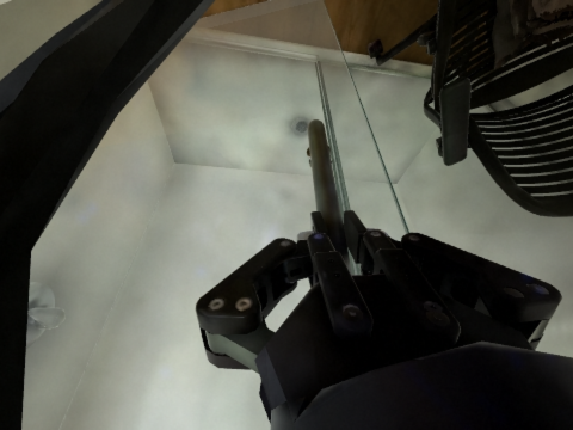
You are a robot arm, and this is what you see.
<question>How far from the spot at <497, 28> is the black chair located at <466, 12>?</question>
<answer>roughly 9 cm</answer>
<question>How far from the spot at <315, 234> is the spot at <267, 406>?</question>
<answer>roughly 8 cm</answer>
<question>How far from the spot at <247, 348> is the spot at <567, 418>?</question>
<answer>roughly 7 cm</answer>
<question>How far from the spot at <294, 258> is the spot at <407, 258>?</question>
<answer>roughly 5 cm</answer>
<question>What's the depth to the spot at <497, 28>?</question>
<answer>Approximately 54 cm.</answer>
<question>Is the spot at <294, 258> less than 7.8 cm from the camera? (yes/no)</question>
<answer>No.</answer>
